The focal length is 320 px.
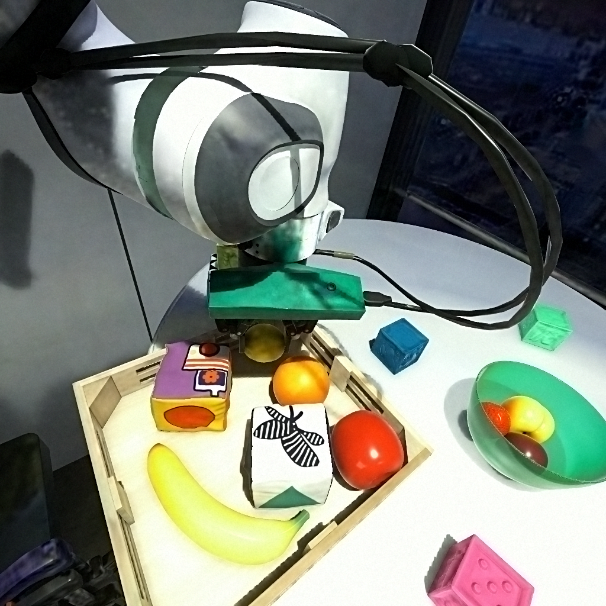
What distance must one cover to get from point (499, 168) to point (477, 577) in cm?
33.4

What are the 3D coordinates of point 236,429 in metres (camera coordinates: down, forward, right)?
(0.155, 0.391, -0.082)

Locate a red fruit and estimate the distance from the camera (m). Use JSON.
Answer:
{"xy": [364, 466], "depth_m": 0.317}

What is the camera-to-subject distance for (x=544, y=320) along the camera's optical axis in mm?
552

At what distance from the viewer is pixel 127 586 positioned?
242mm

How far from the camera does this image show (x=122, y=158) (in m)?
0.18

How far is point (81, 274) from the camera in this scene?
0.86 m

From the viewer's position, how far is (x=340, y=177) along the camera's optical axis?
120.3cm

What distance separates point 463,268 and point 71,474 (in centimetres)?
157.6

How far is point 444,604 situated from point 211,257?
499mm

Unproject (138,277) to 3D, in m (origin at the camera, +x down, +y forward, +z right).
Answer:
(-0.076, 0.965, -0.497)

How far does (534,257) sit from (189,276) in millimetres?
1054

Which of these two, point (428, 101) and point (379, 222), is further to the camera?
point (379, 222)

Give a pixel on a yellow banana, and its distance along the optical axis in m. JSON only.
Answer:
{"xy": [252, 537], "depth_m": 0.283}

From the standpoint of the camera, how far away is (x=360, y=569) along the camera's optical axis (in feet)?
1.01

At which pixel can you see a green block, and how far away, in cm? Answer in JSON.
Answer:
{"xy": [538, 324], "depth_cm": 55.1}

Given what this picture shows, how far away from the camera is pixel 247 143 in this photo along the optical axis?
0.17m

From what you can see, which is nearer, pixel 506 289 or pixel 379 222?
pixel 506 289

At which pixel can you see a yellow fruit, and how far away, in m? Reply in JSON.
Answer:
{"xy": [264, 341], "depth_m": 0.423}

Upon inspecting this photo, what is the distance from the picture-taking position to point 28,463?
1.324ft

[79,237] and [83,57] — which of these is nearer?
[83,57]
